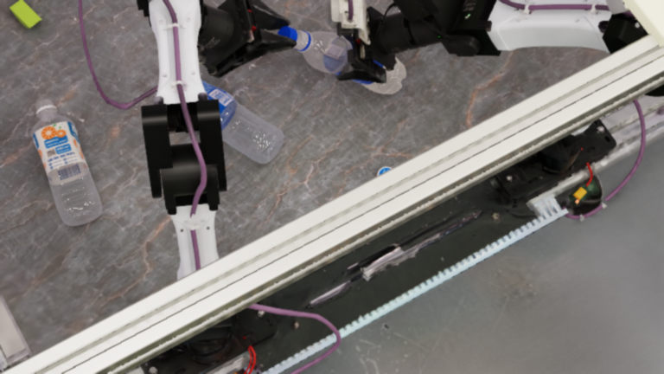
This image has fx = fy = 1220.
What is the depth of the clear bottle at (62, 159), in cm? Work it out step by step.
Actual size ~ 20.7 cm
Edge pixels: (42, 99), (85, 223)
Apparent size = sqrt((85 - 42)**2 + (223 - 99)**2) = 131 px
Depth = focal length * actual size / apparent size = 1220 * 20.7 / 131 = 192.8 cm
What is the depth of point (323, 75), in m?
1.978
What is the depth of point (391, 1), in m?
2.042
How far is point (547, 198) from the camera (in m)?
1.906
